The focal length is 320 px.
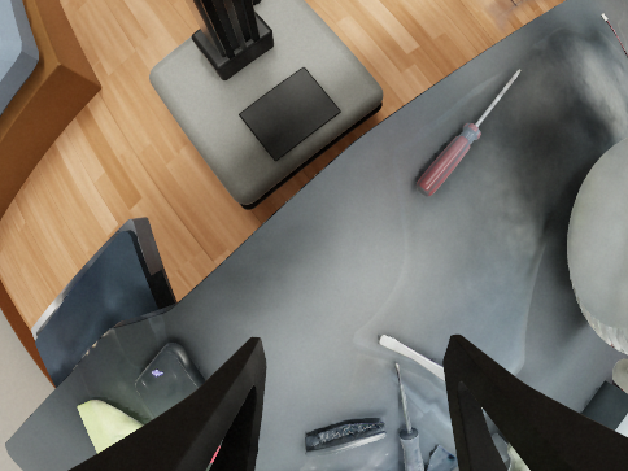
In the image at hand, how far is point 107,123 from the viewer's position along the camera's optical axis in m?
0.88

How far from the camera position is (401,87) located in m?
0.91

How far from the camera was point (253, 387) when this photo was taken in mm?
84

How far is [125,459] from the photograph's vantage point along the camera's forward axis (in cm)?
3.8

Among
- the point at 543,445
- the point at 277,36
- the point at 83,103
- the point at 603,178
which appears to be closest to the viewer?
the point at 543,445

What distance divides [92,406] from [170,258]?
78.4 cm

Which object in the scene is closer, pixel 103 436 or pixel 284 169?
pixel 103 436

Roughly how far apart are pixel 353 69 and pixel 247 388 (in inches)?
31.01

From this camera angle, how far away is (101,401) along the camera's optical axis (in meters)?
0.21

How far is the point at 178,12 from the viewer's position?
2.764 feet

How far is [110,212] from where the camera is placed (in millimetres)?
915

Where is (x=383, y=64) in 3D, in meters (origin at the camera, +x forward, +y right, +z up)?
(0.899, 0.216, 0.543)

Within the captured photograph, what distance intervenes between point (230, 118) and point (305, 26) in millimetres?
308

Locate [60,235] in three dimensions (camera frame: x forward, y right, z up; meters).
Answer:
(0.914, -0.923, -0.022)

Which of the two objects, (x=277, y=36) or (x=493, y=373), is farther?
(x=277, y=36)

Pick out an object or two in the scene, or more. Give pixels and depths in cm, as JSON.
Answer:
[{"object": "red handled screwdriver", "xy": [471, 134], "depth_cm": 19.1}, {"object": "grey-blue screwdriver", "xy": [408, 435], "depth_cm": 21.8}]

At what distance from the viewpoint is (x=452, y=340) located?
88mm

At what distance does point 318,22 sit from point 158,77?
1.439 ft
